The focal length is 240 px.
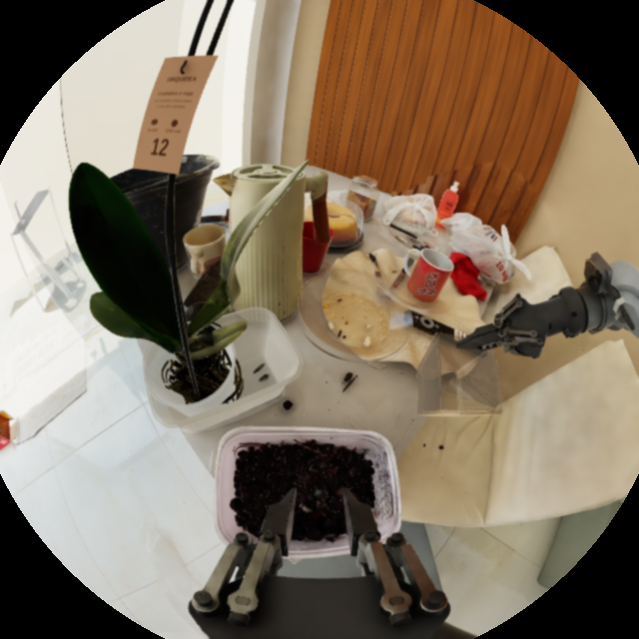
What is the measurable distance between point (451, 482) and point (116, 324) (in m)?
0.86

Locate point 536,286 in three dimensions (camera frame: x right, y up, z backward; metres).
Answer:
(0.637, 0.098, -0.513)

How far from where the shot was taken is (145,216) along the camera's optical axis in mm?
330

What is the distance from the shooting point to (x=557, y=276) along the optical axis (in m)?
0.45

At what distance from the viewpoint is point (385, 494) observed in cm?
22.9

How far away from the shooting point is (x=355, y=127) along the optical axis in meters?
0.97

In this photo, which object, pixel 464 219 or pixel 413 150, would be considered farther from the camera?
pixel 413 150

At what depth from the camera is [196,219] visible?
0.46 meters

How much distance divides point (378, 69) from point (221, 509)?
1.51 metres

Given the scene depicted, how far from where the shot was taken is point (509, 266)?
575mm

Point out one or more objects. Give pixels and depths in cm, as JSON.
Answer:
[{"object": "clear square container", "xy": [463, 381], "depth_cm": 32.5}, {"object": "potted orchid", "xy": [113, 229], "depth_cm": 18.1}, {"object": "clear plate", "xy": [393, 321], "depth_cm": 46.9}, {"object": "pale lilac tub", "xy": [387, 481], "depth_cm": 23.5}, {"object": "tied white plastic bag", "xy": [494, 262], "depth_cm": 57.1}]

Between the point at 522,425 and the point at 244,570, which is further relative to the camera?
the point at 522,425

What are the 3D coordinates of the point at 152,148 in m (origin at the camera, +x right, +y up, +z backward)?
(-0.105, 0.107, -0.101)

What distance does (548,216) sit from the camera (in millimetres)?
597

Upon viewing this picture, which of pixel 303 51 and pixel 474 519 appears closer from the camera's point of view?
pixel 474 519

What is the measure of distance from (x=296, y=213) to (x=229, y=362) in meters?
0.22

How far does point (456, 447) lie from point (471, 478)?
0.12 m

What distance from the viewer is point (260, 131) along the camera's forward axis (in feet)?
3.98
